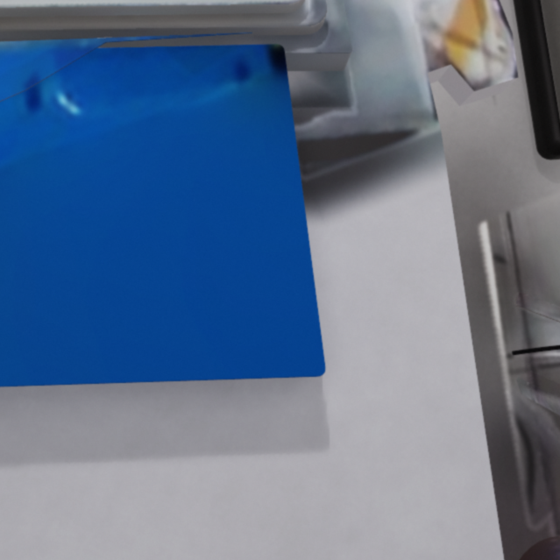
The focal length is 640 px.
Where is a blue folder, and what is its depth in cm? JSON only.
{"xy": [13, 219], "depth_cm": 23.9}
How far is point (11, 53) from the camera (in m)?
0.248
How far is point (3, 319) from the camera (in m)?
0.233
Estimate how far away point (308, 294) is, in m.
0.248
